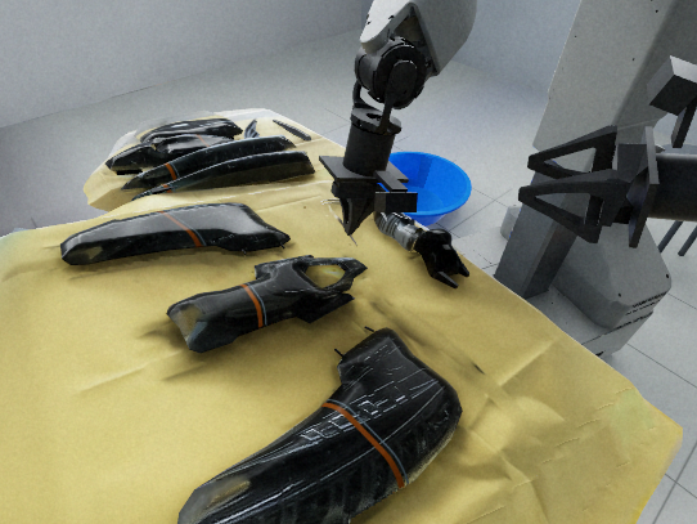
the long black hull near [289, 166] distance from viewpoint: 0.81 metres
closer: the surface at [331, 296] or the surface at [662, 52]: The surface at [331, 296]
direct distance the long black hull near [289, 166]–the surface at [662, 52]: 0.69 metres
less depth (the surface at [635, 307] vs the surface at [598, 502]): The surface at [598, 502]
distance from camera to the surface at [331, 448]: 0.31 metres
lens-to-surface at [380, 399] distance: 0.36 metres
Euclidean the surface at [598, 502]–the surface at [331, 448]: 0.27 metres
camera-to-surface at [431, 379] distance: 0.40 metres
